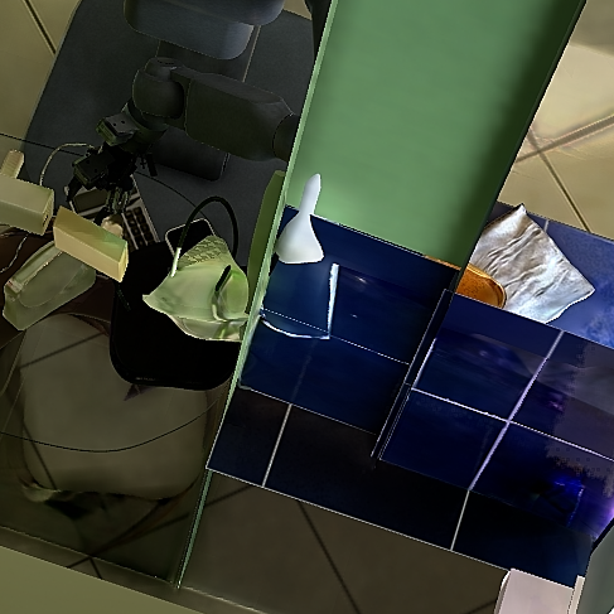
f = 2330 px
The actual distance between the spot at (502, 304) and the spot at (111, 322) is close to 0.74 metres.
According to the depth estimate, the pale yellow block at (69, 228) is 3.15 metres from the camera.
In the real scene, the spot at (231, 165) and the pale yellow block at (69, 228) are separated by 1.29 metres, point to point.
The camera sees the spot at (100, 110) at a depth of 4.43 metres.
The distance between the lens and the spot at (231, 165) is 4.41 metres.
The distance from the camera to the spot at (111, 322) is 3.99 metres.
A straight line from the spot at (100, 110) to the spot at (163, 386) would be 0.68 metres long.
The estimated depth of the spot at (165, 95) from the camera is 3.58 metres.
